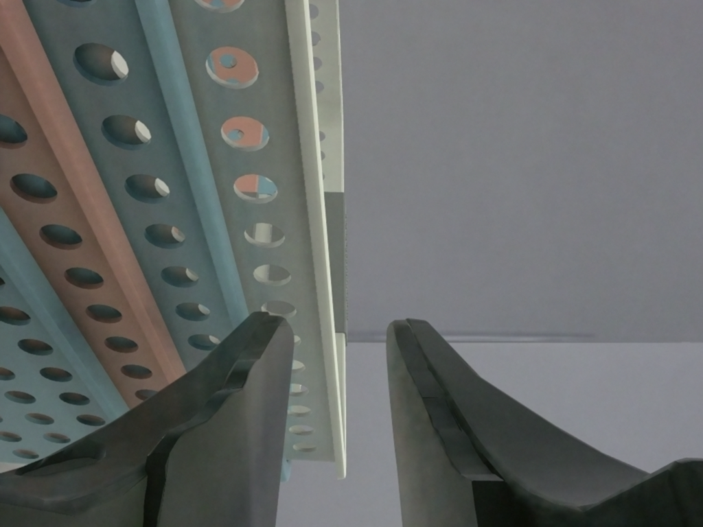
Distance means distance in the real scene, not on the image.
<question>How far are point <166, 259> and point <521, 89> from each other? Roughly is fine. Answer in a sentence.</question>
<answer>The straight-line distance between point <166, 259> and point <521, 89> is 49 centimeters.</answer>
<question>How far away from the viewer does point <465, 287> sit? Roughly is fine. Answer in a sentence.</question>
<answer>The distance between the lens and point <465, 287> is 77 centimeters.</answer>
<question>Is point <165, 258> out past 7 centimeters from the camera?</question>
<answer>Yes.</answer>
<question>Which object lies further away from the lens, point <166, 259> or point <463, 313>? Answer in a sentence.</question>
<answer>Of point <166, 259> and point <463, 313>, the one farther from the camera is point <463, 313>.</answer>
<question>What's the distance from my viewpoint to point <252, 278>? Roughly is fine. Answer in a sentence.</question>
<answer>Point <252, 278> is at a depth of 17 centimeters.</answer>
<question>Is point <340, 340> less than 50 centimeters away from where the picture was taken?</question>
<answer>Yes.</answer>
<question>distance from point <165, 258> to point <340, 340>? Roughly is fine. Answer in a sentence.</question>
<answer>The distance separating point <165, 258> and point <340, 340> is roughly 15 centimeters.</answer>
